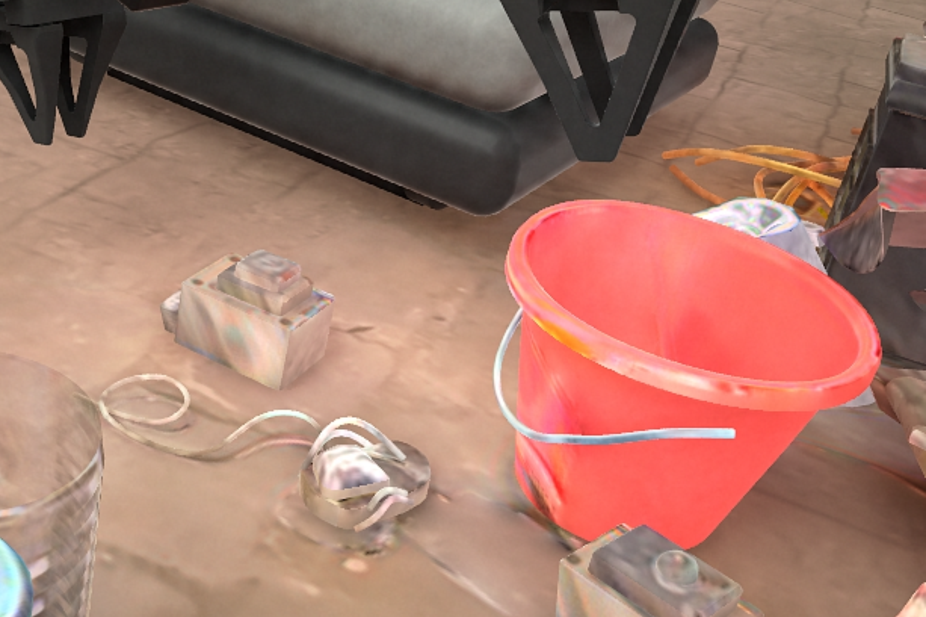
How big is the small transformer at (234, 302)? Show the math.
Actual span ≈ 9.0 cm
Edge pixels: (185, 279), (326, 345)
Span in pixels = √((326 − 185)² + (345 − 279)²) = 156 px
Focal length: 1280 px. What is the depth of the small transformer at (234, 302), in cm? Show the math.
Depth = focal length × actual span ÷ span in pixels = 1280 × 9.0 ÷ 156 = 73.8 cm
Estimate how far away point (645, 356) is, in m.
0.551
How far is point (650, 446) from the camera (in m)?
0.585
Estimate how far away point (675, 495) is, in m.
0.605
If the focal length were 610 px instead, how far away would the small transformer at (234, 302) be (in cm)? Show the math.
Depth = focal length × actual span ÷ span in pixels = 610 × 9.0 ÷ 156 = 35.2 cm
